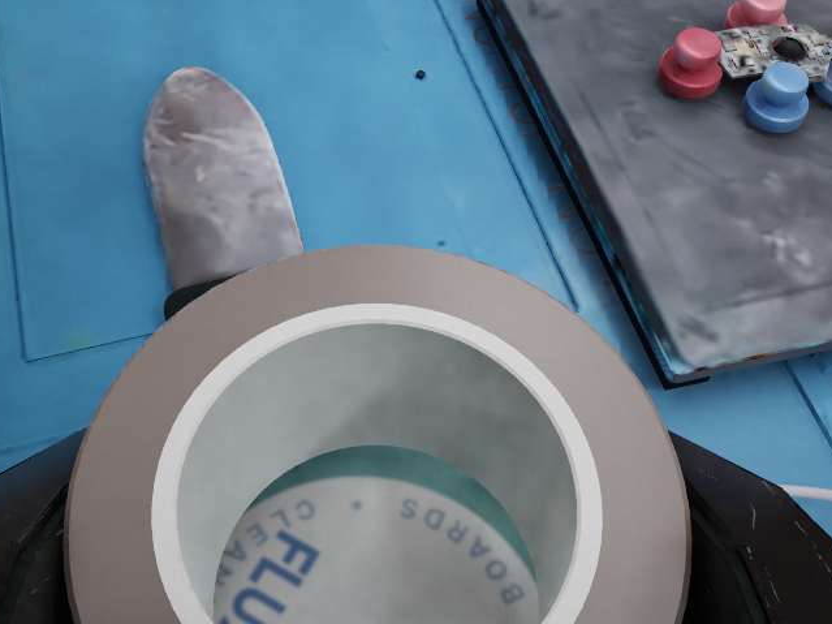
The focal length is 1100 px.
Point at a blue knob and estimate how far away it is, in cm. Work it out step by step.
Pixel: (772, 99)
Edges: (775, 63), (775, 132)
Size in the image = 132 - 63 = 69 px
True size ≈ 1.5 cm
Distance = focal length · true size / size in the image = 1100 · 1.5 / 69 = 23.9 cm
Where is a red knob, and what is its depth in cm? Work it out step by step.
Pixel: (753, 8)
Edges: (730, 7), (786, 2)
Size in the image = √((786 - 730)² + (7 - 2)²) = 56 px
True size ≈ 1.4 cm
Distance = focal length · true size / size in the image = 1100 · 1.4 / 56 = 27.5 cm
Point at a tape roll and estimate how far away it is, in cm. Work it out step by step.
Pixel: (581, 498)
Edges: (84, 434), (669, 434)
Size in the image = 669 - 84 = 585 px
True size ≈ 4.8 cm
Distance = focal length · true size / size in the image = 1100 · 4.8 / 585 = 9.0 cm
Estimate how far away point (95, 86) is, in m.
0.28
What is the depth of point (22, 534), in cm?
8.1
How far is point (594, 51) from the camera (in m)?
0.27
